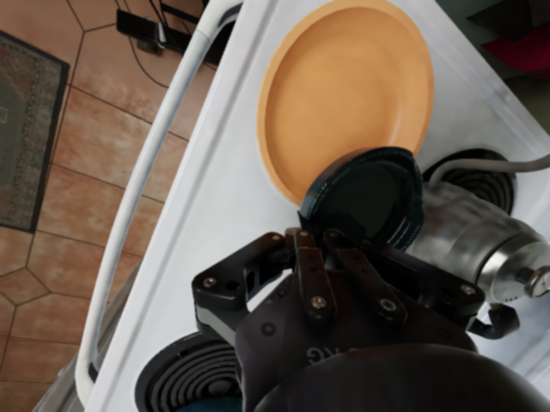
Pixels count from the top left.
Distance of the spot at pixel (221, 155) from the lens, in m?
0.213
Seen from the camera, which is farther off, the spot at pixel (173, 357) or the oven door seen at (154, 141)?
spot at pixel (173, 357)
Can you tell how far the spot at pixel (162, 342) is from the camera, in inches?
10.8
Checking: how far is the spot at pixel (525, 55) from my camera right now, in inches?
17.3
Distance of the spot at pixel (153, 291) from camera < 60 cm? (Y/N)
Y
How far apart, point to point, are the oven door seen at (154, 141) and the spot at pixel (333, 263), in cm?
25.6
